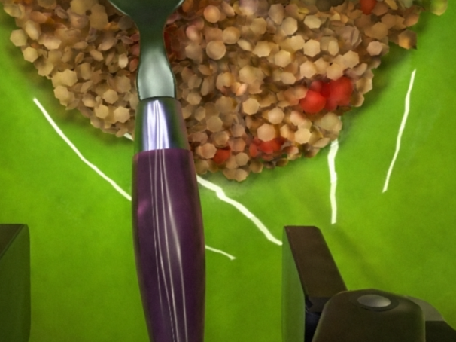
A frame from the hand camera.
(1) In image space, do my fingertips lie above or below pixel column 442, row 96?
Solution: In the image, the fingertips are below pixel column 442, row 96.
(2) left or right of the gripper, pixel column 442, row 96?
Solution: To grasp pixel column 442, row 96, the jaws have to slide right.
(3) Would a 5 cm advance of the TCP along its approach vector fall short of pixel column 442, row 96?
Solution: Yep
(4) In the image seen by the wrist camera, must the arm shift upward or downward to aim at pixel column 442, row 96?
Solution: For the jaws to point directly at pixel column 442, row 96, the camera frame direction is up.
